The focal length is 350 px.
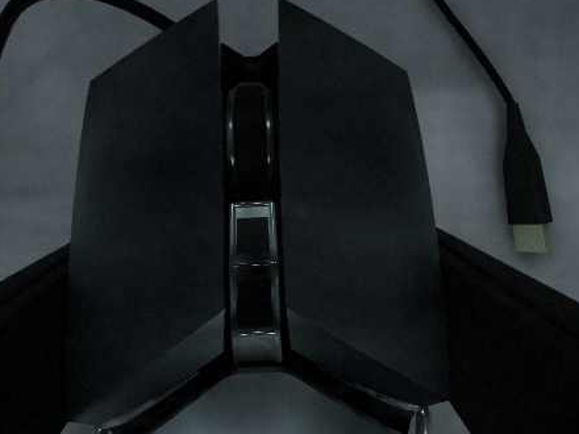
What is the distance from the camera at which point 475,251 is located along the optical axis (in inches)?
2.34

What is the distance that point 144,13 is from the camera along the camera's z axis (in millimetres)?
73

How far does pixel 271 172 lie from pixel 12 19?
0.076m

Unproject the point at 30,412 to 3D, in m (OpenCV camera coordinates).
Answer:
(-0.035, 0.026, 0.046)

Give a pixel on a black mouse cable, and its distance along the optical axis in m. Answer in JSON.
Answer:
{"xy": [530, 183], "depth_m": 0.139}

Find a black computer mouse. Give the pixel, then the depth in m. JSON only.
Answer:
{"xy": [248, 379], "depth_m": 0.052}

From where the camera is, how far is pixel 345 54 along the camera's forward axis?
6.5cm

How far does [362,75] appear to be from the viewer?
0.211 feet

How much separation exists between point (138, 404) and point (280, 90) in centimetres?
5.8

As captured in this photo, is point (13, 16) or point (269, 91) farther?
point (13, 16)

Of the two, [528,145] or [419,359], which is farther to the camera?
[528,145]

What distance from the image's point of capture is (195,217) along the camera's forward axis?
0.054 metres

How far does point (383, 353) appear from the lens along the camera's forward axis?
0.178ft

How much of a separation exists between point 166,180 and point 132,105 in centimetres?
1.7

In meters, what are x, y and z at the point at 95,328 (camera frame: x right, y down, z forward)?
(-0.031, 0.018, 0.054)

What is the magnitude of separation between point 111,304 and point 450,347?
55 millimetres

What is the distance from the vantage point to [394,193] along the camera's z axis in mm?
61

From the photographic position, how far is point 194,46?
62 millimetres
